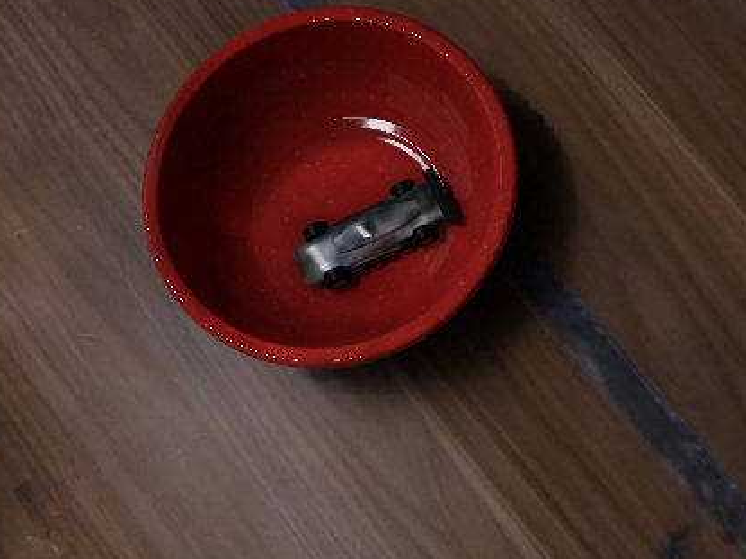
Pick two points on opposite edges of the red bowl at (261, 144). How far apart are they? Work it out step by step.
Actual span ~ 16.5 cm
Opposite edges: (142, 186), (517, 186)
Span in the image = 517 - 142 = 375 px
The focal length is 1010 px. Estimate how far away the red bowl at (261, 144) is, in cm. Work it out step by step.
Depth = focal length * actual span / span in the image = 1010 * 16.5 / 375 = 44.4 cm
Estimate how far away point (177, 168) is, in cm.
45.3
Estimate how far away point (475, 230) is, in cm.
46.3
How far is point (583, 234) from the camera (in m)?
0.476
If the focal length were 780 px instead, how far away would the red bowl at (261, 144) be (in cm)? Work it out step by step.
Depth = focal length * actual span / span in the image = 780 * 16.5 / 375 = 34.3 cm
